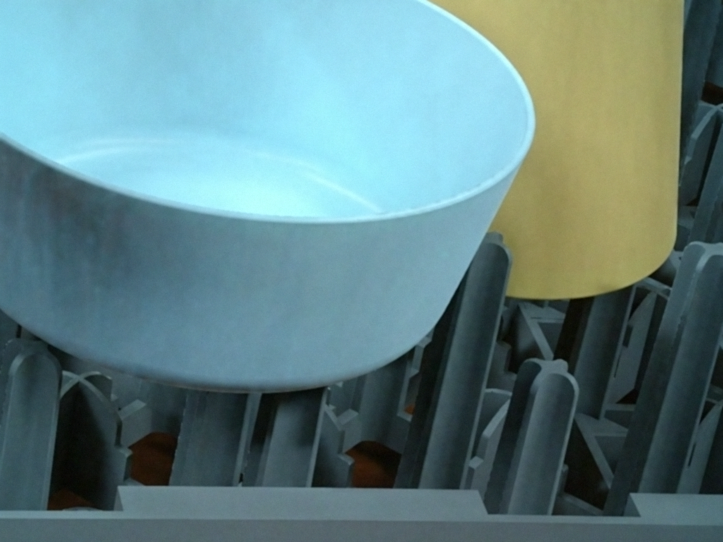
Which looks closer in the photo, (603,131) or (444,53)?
(444,53)

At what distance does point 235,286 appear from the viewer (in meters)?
0.501

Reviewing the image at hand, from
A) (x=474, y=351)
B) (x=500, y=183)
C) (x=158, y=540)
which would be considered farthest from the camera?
(x=474, y=351)

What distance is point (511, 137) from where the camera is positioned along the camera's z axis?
55.0 centimetres

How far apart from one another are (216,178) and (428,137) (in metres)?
0.048

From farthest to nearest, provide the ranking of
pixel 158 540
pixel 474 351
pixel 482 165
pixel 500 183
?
pixel 474 351
pixel 482 165
pixel 500 183
pixel 158 540

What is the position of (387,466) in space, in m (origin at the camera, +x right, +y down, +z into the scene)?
(0.006, 0.049, 0.694)

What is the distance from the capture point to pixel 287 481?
1.829 feet

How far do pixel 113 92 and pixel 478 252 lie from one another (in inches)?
3.35

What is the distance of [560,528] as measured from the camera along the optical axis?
50.3cm

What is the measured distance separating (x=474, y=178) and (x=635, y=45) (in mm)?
72

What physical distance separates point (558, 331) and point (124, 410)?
133 millimetres

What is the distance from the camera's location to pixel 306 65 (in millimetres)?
596

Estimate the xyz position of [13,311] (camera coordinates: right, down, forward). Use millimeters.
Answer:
(-65, 8, 526)

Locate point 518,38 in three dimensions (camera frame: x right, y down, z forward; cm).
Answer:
(3.4, -5.1, 61.2)

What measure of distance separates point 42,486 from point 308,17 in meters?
0.120

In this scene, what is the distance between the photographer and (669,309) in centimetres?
62.9

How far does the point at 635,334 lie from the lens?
71.5 centimetres

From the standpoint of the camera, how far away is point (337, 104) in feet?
1.953

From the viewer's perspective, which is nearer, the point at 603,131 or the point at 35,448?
the point at 35,448

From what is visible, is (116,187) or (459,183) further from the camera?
(459,183)

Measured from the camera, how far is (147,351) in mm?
514

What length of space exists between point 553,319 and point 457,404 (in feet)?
0.385
